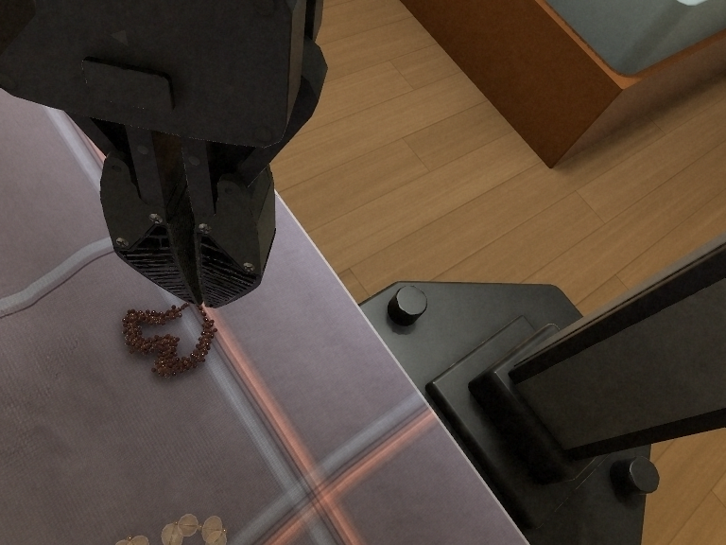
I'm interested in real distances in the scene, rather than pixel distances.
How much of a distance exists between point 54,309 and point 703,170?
1909 mm

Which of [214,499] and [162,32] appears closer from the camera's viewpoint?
[162,32]

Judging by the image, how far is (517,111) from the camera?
1.519 meters

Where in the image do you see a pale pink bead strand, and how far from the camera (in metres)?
[209, 529], 0.249 metres

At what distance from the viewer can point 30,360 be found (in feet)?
0.886

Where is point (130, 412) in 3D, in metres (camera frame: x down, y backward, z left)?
(0.071, -0.271, 0.118)

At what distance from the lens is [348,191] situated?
131.1 centimetres

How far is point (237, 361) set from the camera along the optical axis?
29.5 centimetres

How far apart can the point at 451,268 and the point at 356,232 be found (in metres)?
0.243

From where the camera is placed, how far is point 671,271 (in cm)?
50.7

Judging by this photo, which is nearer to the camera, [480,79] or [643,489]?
[643,489]

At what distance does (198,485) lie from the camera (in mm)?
264

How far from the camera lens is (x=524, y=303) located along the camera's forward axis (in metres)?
0.944

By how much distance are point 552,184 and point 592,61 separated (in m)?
0.337

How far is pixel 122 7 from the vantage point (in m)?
0.118

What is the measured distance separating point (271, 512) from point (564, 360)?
1.551ft

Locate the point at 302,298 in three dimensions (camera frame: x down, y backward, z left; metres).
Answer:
(0.016, -0.321, 0.037)

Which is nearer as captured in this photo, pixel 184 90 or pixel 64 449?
pixel 184 90

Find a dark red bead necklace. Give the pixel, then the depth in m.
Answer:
(201, 349), 0.291 m
